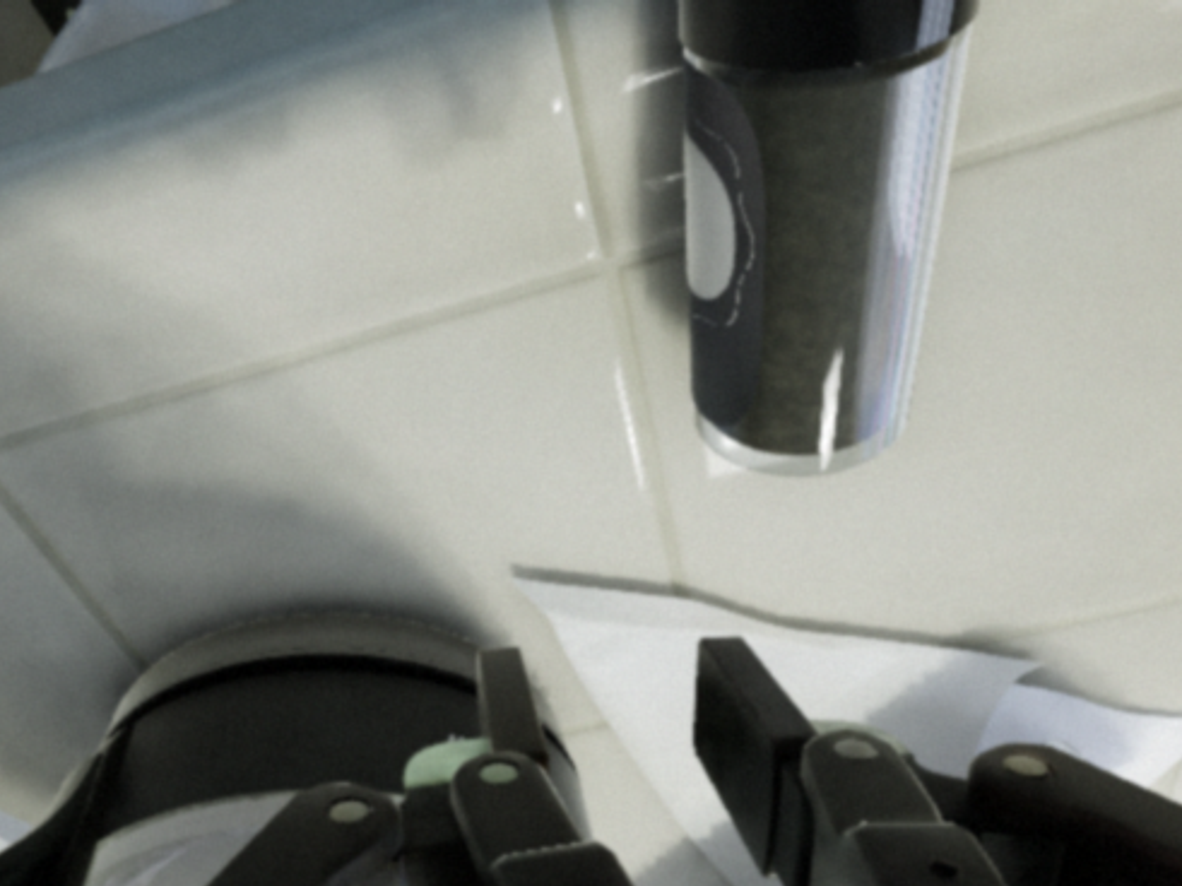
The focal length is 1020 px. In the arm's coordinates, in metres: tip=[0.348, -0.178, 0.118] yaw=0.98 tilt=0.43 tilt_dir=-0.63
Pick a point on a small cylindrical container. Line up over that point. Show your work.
Small cylindrical container: pixel (810, 186)
Where the gripper would land: (550, 395)
Gap right in the picture ≈ 0.033 m
Gap up in the picture ≈ 0.066 m
Picture right, in the arm's axes = (cos(yaw), sin(yaw)) = (cos(0.98), sin(0.98)) = (0.557, 0.830)
Picture up, in the arm's axes = (-sin(yaw), cos(yaw)) = (-0.830, 0.557)
Move = gap right × picture right + gap up × picture up = 0.033 × (0.557, 0.830) + 0.066 × (-0.830, 0.557) = (-0.036, 0.064) m
Target = tip + move = (0.348, -0.178) + (-0.036, 0.064) = (0.312, -0.114) m
Length of the move = √((-0.036)² + 0.064²) = 0.073 m
Lined up before the move (within 0.02 m)? 0.073 ≥ 0.02, so no
